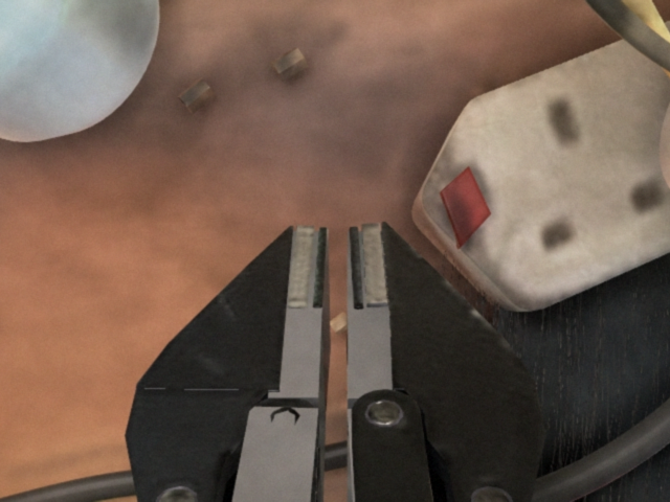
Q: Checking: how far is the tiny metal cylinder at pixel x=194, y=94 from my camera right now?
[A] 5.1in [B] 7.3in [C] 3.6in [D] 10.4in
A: B
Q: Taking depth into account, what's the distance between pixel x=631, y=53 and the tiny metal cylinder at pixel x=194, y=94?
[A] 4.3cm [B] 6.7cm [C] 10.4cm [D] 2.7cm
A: C
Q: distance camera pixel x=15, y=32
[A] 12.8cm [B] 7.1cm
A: A
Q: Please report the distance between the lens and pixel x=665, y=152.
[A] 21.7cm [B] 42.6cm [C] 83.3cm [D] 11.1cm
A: D
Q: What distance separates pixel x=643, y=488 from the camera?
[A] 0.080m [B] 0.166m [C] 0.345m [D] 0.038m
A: B
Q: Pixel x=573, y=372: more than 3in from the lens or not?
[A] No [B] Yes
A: B
